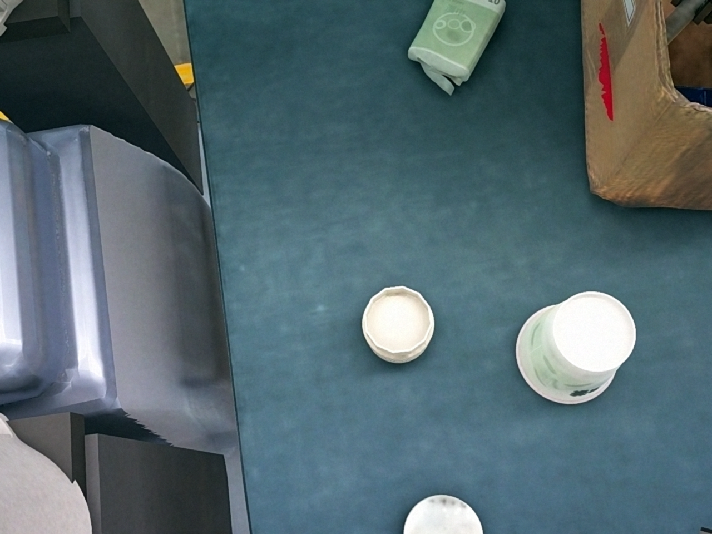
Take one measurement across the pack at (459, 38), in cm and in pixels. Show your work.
Physical size ≈ 5.5 cm
Opposite edges: (425, 20), (483, 51)
Apparent size = sqrt((483 - 425)^2 + (51 - 20)^2) = 66 px
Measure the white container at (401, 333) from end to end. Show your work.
Physical size ≈ 5.2 cm
Opposite edges: (376, 294), (420, 354)
Apparent size = sqrt((420 - 376)^2 + (354 - 294)^2) = 74 px
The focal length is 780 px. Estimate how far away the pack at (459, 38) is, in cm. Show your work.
Depth = focal length * physical size / apparent size = 780 * 5.5 / 66 = 65.0 cm
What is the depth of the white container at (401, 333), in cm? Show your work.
Depth = focal length * physical size / apparent size = 780 * 5.2 / 74 = 54.8 cm
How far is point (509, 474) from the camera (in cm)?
55.1
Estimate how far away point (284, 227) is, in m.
0.611
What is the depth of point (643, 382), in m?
0.563
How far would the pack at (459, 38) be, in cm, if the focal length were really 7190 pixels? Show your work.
Depth = focal length * physical size / apparent size = 7190 * 5.5 / 66 = 599.2 cm
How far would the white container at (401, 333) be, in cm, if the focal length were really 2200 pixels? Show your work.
Depth = focal length * physical size / apparent size = 2200 * 5.2 / 74 = 154.6 cm
